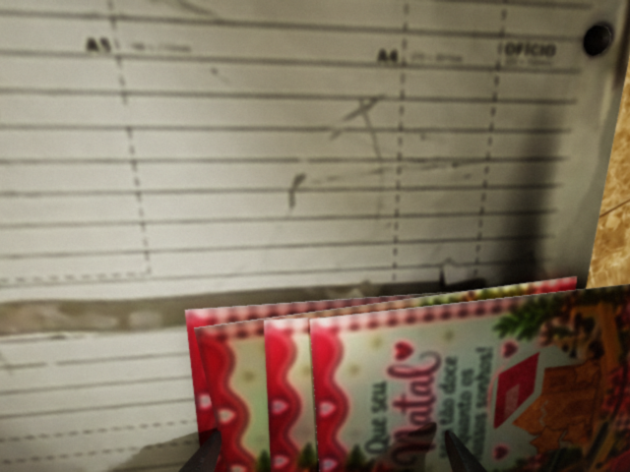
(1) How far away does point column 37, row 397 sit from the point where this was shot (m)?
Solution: approximately 0.129 m
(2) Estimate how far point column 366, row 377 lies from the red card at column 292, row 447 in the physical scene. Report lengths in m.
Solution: approximately 0.043 m
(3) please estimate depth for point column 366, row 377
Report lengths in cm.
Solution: approximately 12.8 cm
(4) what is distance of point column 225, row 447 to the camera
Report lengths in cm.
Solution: approximately 13.6 cm
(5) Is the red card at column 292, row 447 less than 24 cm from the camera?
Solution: yep
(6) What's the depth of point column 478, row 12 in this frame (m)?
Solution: approximately 0.107 m
